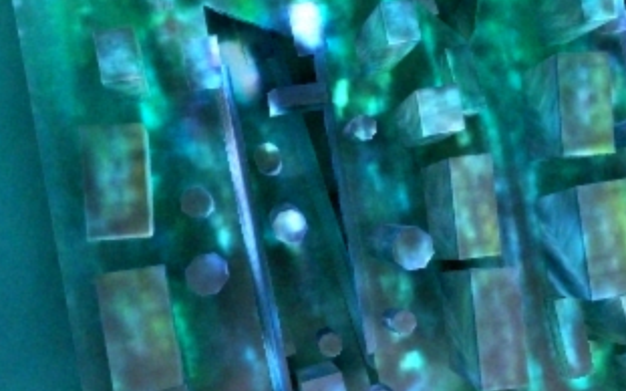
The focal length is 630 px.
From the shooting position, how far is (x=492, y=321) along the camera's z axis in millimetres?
111

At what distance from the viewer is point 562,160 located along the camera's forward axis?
0.433 ft

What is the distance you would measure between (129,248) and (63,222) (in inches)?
0.51

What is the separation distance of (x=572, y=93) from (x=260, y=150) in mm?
61

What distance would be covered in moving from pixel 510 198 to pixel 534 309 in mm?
24

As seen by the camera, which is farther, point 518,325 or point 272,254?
point 272,254

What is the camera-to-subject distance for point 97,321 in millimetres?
120

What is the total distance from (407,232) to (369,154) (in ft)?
0.075

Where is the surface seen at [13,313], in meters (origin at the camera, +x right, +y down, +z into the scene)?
(-0.064, 0.026, 0.138)

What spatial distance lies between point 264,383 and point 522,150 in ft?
0.233

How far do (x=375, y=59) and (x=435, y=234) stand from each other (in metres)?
0.036

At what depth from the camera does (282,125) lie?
0.144 metres

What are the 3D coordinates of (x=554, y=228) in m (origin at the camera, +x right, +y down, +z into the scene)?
(0.049, 0.007, 0.125)

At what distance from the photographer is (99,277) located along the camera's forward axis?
107 millimetres

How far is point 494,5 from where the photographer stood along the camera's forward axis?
133 mm

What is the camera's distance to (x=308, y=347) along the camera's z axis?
0.140m

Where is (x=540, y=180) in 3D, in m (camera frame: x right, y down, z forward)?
(0.048, -0.003, 0.131)

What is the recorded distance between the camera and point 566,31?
12.3 cm

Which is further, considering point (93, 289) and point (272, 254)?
point (272, 254)

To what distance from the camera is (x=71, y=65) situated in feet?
0.405

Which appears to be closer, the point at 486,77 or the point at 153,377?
the point at 153,377
